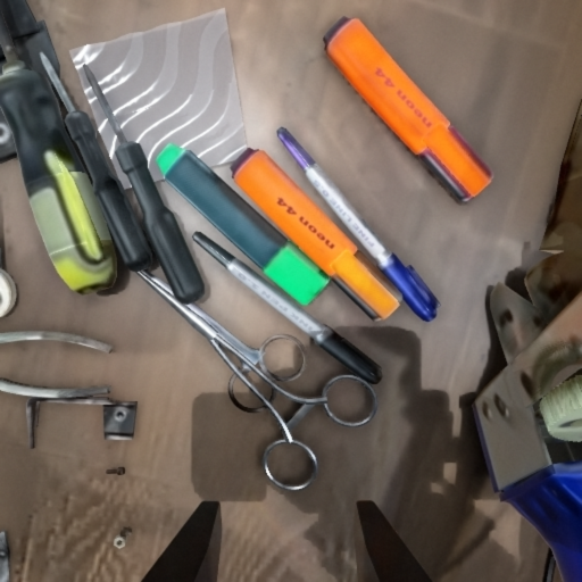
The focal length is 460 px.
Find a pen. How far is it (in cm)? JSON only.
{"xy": [357, 224], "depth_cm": 25.9}
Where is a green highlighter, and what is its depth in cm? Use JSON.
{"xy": [298, 281], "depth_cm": 25.6}
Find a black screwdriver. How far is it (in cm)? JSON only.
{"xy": [189, 284], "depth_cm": 25.2}
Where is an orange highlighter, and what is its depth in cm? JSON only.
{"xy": [287, 208], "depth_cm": 25.3}
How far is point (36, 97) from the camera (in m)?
0.233
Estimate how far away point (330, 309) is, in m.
0.274
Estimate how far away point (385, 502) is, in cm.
28.8
